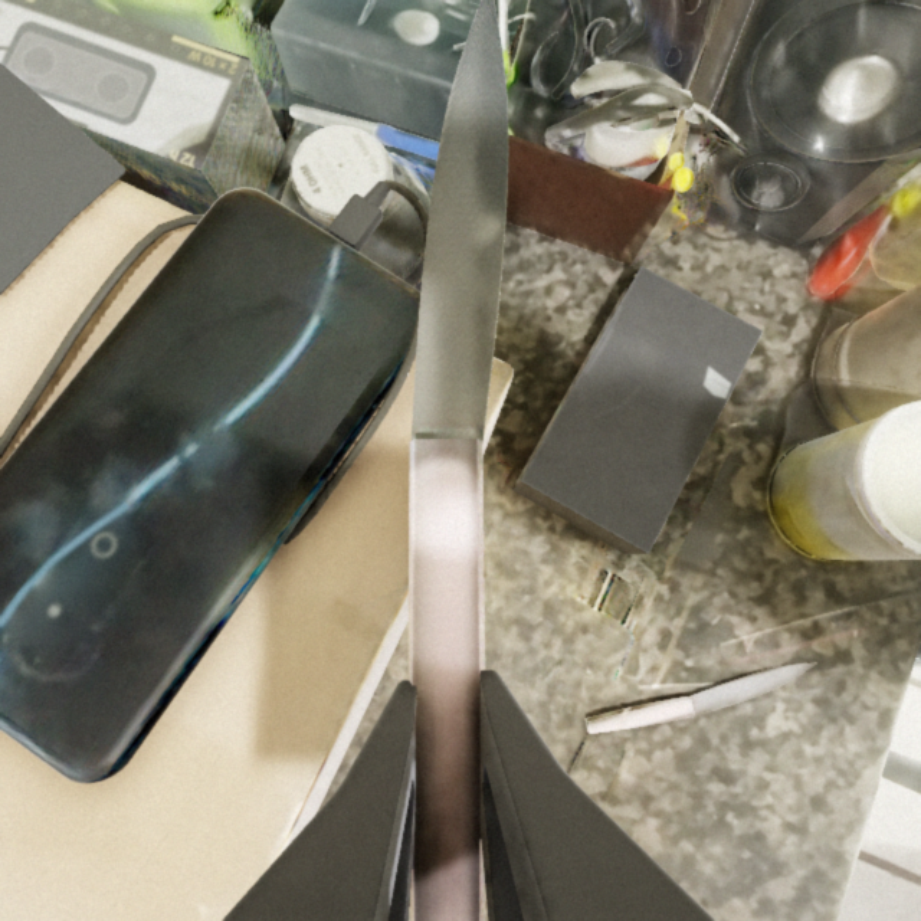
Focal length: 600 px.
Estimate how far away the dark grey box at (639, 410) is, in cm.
44.4
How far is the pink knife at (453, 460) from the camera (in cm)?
11.5
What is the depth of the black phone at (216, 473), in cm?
15.7
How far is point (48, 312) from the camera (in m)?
0.167
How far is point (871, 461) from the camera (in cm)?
36.3
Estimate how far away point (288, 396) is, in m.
0.156
